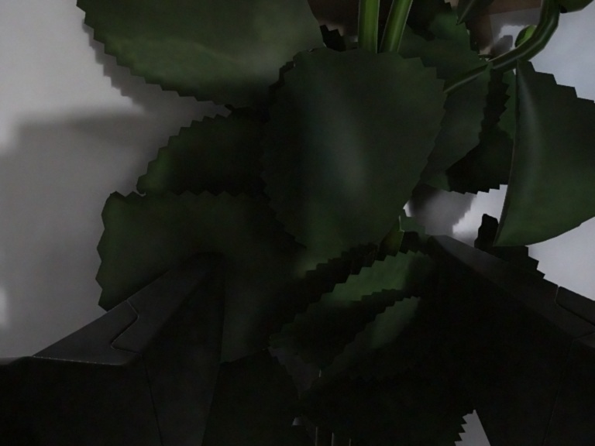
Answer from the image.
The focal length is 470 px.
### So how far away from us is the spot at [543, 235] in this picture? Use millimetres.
105

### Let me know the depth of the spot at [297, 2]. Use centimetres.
10.1

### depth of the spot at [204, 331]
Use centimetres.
8.7

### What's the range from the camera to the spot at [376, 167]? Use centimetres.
9.8

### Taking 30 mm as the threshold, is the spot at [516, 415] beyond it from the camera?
yes

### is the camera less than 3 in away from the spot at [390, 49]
no

